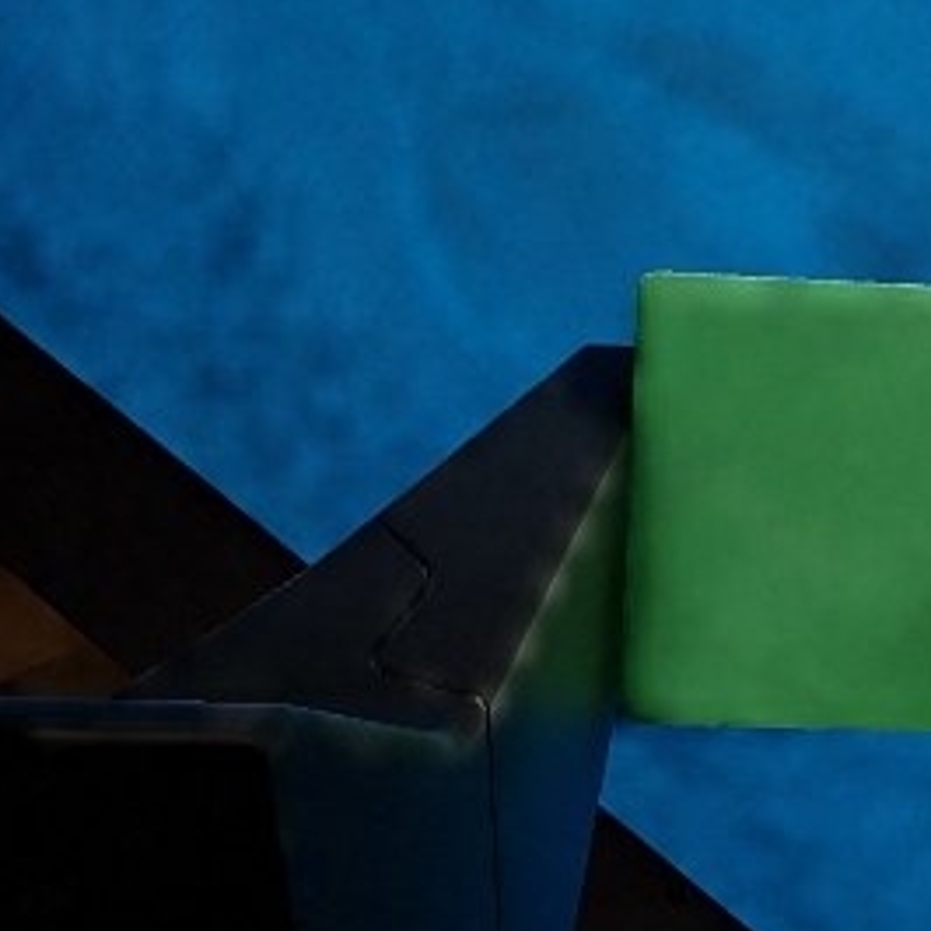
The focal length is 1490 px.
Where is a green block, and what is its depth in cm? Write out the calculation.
Position in the image: (897, 488)
Edge pixels: (853, 727), (871, 283)
Size in pixels = √((871 - 853)² + (727 - 283)²) = 444 px
Real size ≈ 2.8 cm
Distance from the camera = focal length · real size / size in pixels = 1490 · 2.8 / 444 = 9.4 cm
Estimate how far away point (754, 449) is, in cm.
9.1
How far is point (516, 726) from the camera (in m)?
0.067
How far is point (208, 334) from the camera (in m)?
0.282
